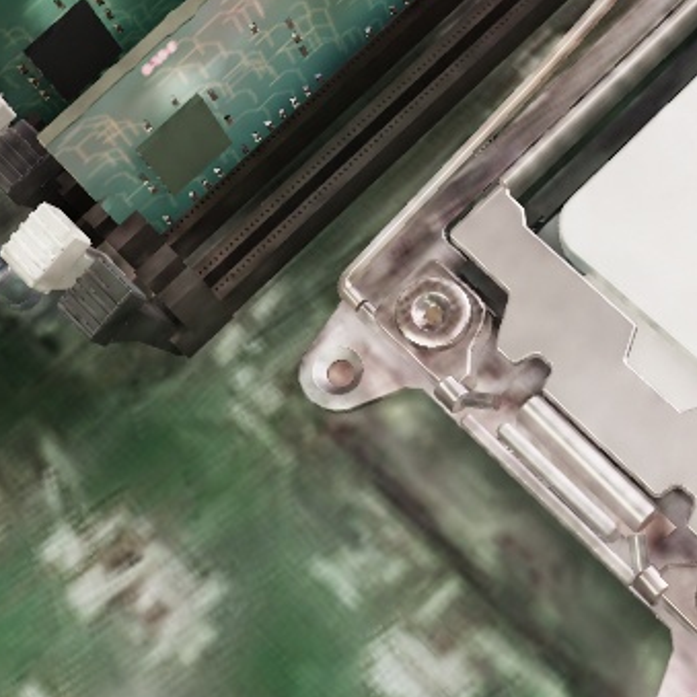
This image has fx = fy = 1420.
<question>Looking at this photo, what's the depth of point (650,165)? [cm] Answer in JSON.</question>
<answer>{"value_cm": 15.9}</answer>
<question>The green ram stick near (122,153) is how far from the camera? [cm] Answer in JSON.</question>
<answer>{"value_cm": 15.9}</answer>
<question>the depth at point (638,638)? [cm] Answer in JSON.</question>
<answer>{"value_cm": 15.0}</answer>
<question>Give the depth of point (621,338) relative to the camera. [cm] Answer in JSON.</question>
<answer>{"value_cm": 15.4}</answer>
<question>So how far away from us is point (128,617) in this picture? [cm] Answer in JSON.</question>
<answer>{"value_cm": 16.4}</answer>
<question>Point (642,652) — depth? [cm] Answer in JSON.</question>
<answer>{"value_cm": 14.9}</answer>
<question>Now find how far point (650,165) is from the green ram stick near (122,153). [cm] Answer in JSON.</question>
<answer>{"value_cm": 5.9}</answer>
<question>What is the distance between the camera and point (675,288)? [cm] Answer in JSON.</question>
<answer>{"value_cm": 15.4}</answer>
